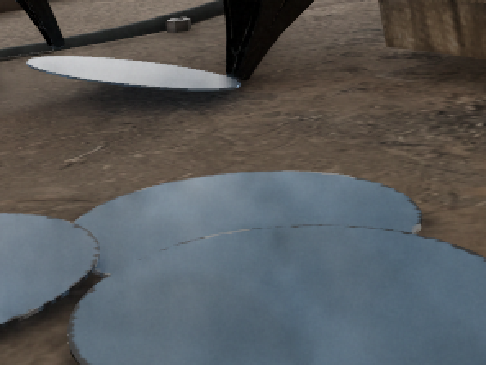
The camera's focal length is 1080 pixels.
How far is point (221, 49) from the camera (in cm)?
73.2
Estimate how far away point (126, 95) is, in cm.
60.6
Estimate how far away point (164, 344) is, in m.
0.269
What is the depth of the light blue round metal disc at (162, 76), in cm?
58.3
